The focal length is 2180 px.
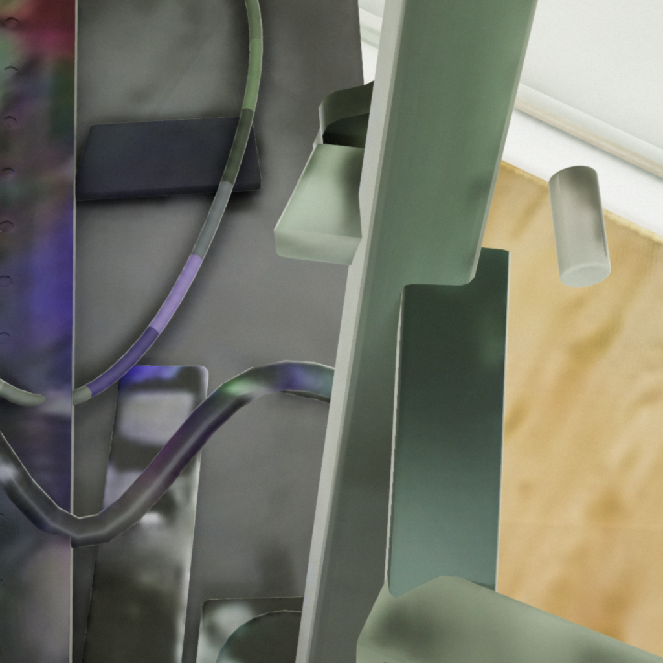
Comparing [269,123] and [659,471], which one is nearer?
[269,123]

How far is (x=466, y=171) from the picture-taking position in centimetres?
45.8

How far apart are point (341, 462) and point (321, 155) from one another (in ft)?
0.321

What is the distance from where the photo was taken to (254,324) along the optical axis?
2.810 ft

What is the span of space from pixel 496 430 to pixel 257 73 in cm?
44.2

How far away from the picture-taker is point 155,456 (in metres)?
0.816

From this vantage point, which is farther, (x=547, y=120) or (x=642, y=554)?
(x=547, y=120)

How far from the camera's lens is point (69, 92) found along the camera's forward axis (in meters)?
0.884

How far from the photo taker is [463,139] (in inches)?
17.62

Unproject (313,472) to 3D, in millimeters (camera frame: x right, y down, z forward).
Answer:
(-7, 53, 824)

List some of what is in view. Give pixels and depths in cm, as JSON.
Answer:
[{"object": "cord", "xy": [181, 285], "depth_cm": 84.9}]

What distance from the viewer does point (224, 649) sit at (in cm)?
76.3

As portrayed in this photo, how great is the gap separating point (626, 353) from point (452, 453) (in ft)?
4.190

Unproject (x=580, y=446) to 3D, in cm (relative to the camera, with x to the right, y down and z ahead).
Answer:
(19.4, 8.9, 169.9)

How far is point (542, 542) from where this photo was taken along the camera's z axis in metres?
1.654

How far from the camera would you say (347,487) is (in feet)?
1.908

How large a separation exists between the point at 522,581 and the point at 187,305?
0.826 metres

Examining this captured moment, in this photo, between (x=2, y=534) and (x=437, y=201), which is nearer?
(x=437, y=201)
